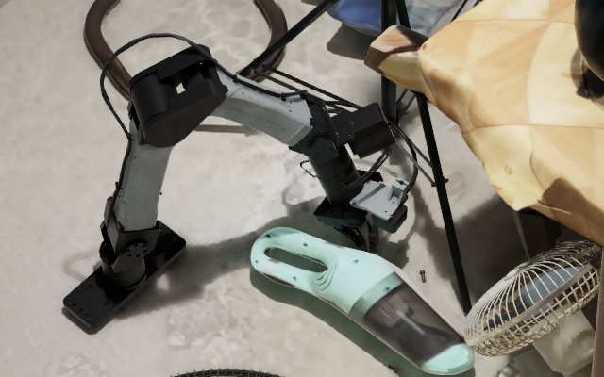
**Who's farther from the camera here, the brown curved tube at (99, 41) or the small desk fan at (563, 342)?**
brown curved tube

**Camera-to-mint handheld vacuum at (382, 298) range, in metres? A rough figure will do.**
2.8

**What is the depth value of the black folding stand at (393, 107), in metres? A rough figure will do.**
3.0

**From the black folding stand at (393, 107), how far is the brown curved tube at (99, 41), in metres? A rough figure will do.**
0.5

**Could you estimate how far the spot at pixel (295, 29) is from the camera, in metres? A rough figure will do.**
2.9

